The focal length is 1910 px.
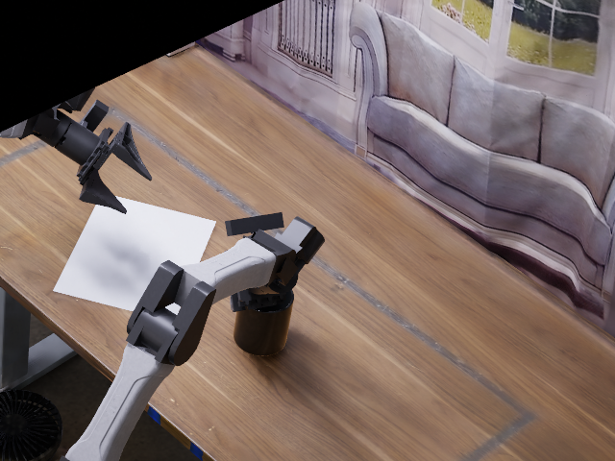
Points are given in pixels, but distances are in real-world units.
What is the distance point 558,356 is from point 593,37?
57.2 cm

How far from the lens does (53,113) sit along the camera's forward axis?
3.069 meters

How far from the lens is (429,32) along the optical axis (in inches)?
131.86

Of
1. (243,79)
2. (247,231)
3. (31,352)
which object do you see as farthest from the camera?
(31,352)

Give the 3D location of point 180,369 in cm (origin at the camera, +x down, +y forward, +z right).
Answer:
(23.0, 316.0, -21.1)

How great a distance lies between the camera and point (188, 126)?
11.978 ft

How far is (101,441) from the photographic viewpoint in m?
2.753

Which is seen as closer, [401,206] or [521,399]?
[521,399]

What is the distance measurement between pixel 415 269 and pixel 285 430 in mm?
482

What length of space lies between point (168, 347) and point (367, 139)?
0.990m

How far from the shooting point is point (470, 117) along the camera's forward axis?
333.6 centimetres

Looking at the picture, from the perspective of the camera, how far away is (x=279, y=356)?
10.542 ft

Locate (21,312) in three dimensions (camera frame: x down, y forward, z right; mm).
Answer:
(177, 4104, -616)

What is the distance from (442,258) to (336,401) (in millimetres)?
432

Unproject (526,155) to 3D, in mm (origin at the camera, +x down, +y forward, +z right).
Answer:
(-131, 3322, 381)

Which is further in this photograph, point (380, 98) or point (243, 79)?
point (243, 79)

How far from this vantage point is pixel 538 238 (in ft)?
11.205

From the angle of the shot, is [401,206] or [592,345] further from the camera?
[401,206]

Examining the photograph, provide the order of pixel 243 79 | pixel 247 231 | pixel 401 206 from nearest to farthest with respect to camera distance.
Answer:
pixel 247 231, pixel 401 206, pixel 243 79

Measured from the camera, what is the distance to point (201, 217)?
136.05 inches

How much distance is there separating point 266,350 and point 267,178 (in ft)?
1.558

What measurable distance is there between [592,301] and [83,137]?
0.940m

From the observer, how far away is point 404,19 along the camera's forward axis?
3399 mm
